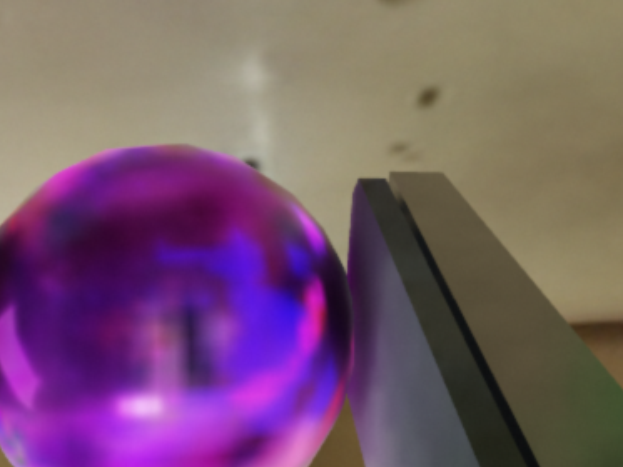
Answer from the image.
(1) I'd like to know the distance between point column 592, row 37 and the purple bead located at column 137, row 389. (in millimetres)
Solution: Roughly 223mm in a straight line.
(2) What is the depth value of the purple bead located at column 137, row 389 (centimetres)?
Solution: Approximately 6.1cm.
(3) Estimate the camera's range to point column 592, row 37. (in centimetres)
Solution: Estimated at 26.1cm.
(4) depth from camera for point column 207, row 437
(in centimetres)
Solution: I'd estimate 6.2cm.
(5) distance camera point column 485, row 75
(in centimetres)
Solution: It's roughly 27.1cm from the lens.
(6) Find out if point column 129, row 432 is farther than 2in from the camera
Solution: Yes.
